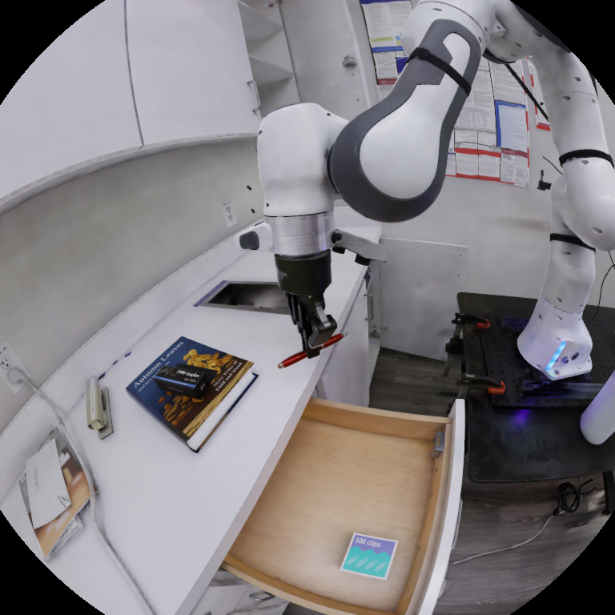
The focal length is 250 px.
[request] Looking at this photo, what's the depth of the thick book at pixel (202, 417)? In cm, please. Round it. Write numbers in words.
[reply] thirty-six centimetres
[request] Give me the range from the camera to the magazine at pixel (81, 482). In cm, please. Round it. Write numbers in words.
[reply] twenty-five centimetres
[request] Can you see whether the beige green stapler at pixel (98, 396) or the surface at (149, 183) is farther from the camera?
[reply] the surface at (149, 183)
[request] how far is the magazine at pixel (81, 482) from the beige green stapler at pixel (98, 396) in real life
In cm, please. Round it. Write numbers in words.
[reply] twenty-one centimetres
